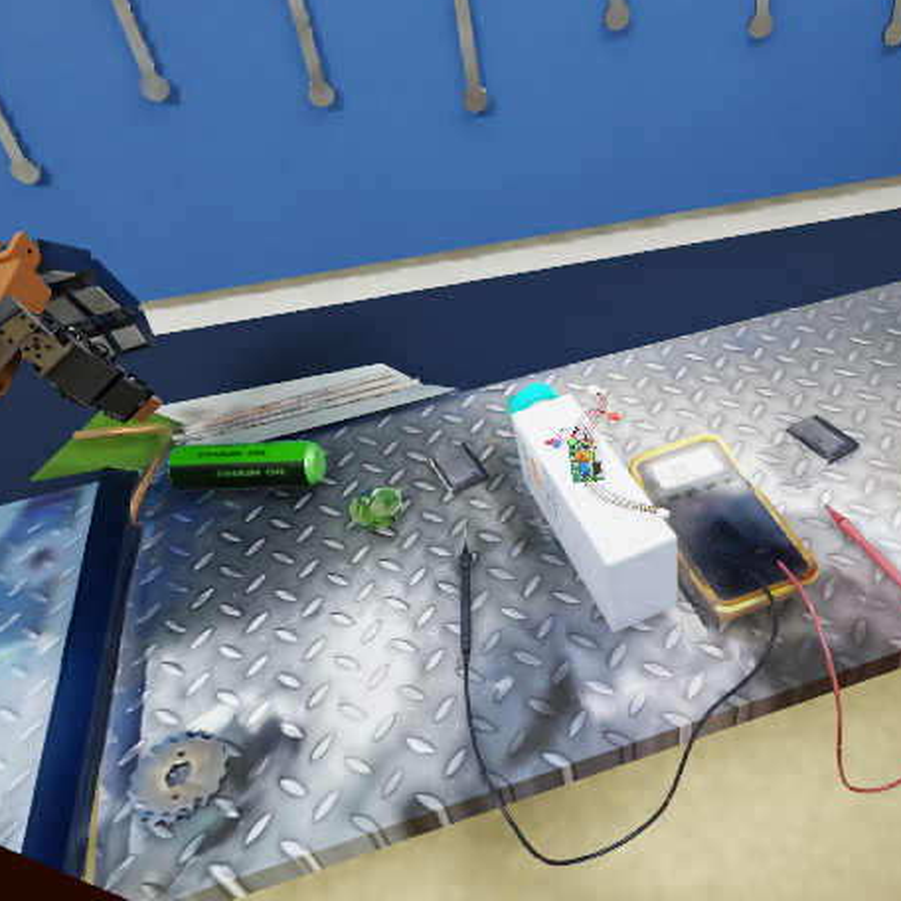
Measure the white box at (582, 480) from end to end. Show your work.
True span ≈ 22.2 cm
Edge pixels: (537, 402), (660, 612)
Span in the image = sqrt((660 - 537)^2 + (612 - 402)^2) = 243 px
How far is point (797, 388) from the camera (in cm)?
89.6
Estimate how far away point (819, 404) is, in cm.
87.4
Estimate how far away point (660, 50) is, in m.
1.057
